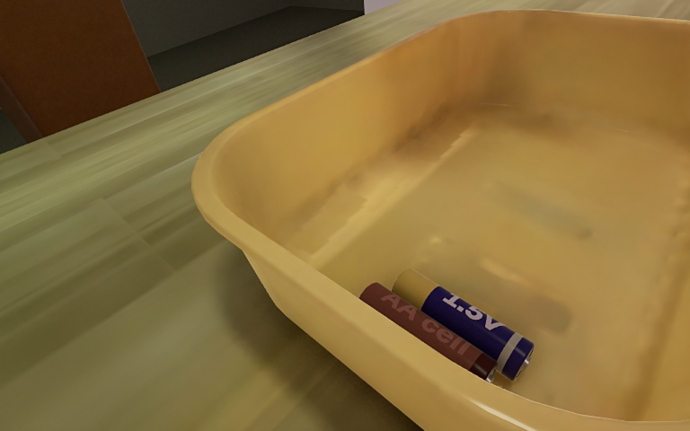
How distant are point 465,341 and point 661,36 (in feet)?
0.672

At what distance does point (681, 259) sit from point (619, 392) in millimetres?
70

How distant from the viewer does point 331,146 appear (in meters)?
0.190

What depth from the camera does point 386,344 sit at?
0.072 metres

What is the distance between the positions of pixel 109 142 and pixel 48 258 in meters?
0.128

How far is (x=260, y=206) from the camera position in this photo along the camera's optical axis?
163 mm

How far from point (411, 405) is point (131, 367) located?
107 mm

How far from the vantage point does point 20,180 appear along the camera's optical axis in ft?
0.844

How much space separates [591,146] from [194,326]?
233mm

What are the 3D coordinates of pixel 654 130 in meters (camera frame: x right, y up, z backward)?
(0.180, 0.050, -0.217)

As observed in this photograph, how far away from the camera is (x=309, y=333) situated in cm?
13.3

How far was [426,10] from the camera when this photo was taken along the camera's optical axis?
503 mm

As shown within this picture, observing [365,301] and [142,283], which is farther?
[142,283]

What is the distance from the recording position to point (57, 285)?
0.177 meters

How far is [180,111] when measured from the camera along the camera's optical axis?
0.321 metres

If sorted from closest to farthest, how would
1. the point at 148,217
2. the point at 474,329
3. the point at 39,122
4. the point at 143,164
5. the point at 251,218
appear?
1. the point at 474,329
2. the point at 251,218
3. the point at 148,217
4. the point at 143,164
5. the point at 39,122

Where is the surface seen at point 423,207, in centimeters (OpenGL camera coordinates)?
(4.0, 0.4, -19.2)

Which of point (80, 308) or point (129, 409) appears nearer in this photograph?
point (129, 409)

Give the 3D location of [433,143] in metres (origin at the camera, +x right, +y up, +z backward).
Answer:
(0.057, 0.046, -0.238)

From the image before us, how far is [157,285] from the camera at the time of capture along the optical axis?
17.2cm

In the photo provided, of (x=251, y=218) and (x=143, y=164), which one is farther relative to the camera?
(x=143, y=164)

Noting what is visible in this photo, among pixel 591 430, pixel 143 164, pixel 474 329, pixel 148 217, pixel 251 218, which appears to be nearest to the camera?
pixel 591 430

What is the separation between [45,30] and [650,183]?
1.652 ft
